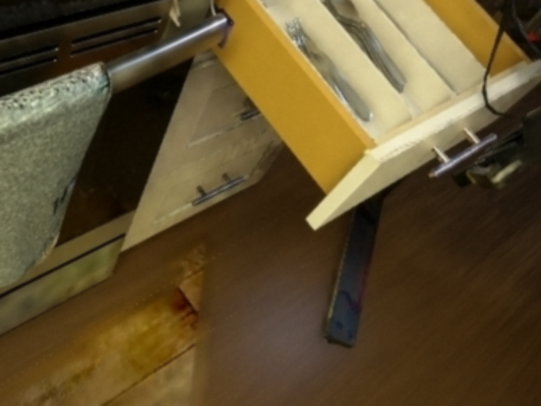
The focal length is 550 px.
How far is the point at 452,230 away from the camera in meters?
1.844

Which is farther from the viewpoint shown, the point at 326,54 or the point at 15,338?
the point at 15,338

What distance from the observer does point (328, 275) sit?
1555 millimetres

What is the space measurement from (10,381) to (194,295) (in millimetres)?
471

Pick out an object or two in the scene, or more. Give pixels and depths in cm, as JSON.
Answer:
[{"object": "fork", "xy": [356, 103], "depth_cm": 77.4}, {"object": "spoon", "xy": [342, 2], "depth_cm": 85.1}, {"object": "drawer", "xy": [334, 160], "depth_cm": 67.3}]

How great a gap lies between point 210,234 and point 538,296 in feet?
3.657

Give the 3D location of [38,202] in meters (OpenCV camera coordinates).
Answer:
(-0.257, -0.001, 0.586)

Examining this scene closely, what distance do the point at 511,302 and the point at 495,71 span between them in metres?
1.114

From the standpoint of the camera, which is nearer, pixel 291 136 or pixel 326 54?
pixel 291 136

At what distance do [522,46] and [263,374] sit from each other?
2.870ft

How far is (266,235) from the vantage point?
5.052 feet

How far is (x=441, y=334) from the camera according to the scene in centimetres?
160.7

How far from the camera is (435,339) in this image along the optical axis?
1.589 metres

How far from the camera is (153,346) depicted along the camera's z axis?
124.8cm

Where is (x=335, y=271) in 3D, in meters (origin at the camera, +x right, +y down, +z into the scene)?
(0.183, 0.198, 1.572)

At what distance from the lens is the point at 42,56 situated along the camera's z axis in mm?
514

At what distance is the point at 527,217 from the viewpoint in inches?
79.66

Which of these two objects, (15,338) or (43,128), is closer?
(43,128)
